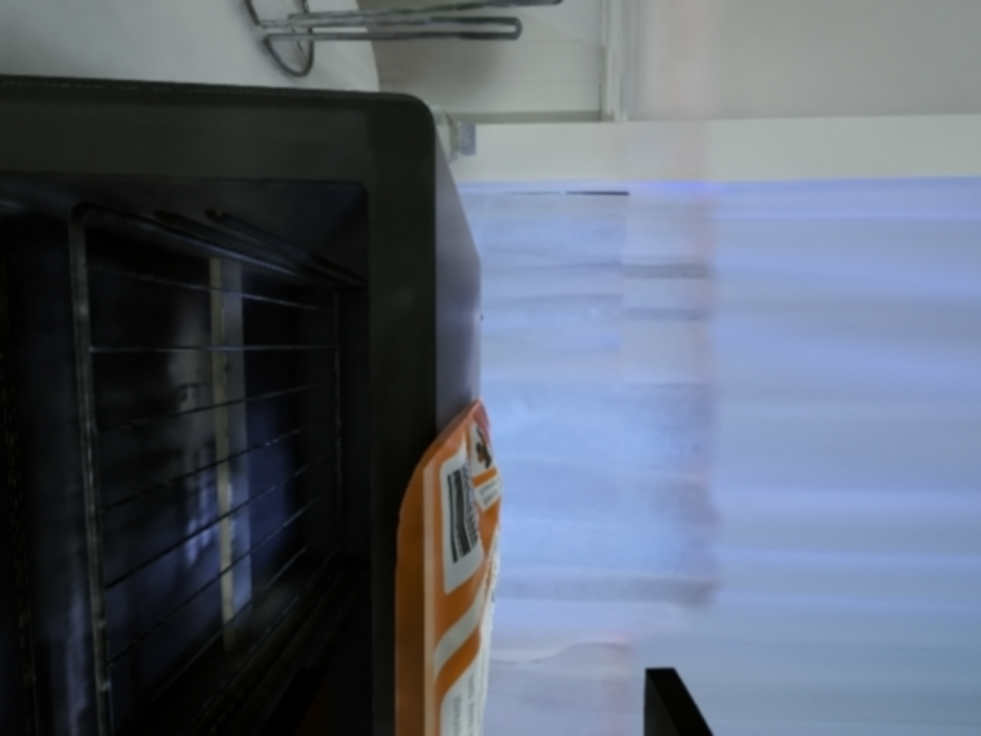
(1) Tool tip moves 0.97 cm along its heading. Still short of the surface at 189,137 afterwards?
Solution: yes
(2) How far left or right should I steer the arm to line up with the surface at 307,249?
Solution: left by 9.9 cm
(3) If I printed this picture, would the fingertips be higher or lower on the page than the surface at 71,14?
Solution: lower
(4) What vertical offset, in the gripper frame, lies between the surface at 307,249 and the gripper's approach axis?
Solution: up by 14.0 cm
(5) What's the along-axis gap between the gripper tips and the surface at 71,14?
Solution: 10.6 cm
